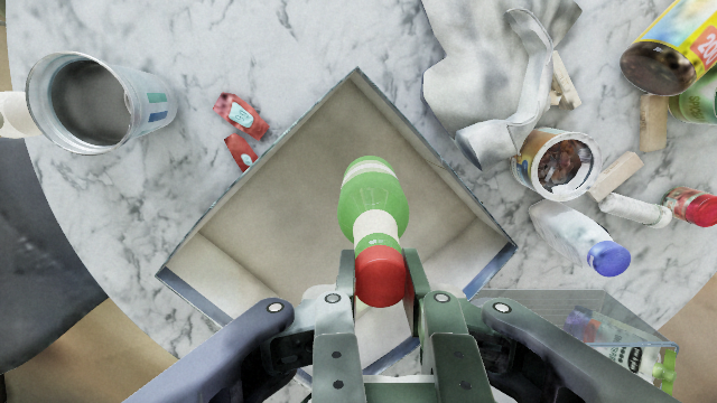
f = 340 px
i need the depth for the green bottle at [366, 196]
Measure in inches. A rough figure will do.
It's about 8 in away.
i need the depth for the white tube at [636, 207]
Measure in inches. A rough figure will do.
It's about 18 in away.
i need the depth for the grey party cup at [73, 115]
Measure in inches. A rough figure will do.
It's about 14 in away.
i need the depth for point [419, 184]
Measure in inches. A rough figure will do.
It's about 19 in away.
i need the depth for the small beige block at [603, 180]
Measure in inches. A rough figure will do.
It's about 18 in away.
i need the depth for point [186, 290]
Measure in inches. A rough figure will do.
It's about 15 in away.
